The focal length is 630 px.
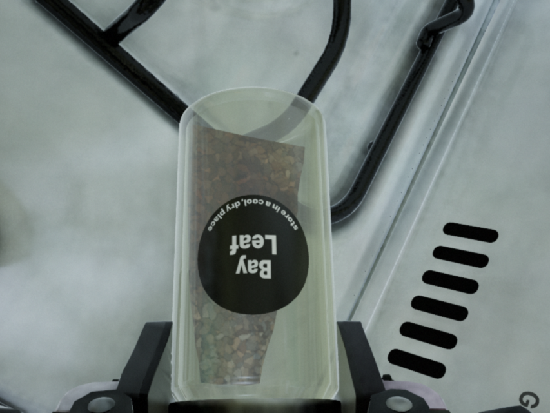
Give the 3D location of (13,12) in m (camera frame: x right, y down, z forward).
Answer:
(-0.077, -0.057, 0.183)

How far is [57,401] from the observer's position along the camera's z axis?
182mm

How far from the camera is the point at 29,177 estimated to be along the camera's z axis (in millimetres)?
182

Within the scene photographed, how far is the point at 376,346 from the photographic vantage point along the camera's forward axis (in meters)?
0.23

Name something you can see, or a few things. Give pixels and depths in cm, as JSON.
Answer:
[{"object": "stove grate", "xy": [121, 24], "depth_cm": 19.0}, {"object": "spice jar", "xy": [224, 260], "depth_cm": 14.9}]

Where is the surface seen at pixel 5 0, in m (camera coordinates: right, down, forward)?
(-0.078, -0.060, 0.182)

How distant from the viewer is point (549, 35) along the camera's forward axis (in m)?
0.28

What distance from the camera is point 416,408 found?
119mm

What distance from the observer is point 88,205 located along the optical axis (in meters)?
0.19

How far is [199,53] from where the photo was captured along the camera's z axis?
247mm

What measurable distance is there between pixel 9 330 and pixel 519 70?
0.23m

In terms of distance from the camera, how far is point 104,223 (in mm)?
194

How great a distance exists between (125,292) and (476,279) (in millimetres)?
121

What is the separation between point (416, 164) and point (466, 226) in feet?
0.15

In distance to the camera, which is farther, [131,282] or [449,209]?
[449,209]

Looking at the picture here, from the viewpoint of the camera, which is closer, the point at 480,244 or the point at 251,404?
the point at 251,404

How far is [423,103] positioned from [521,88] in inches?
1.59

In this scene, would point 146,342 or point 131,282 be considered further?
point 131,282
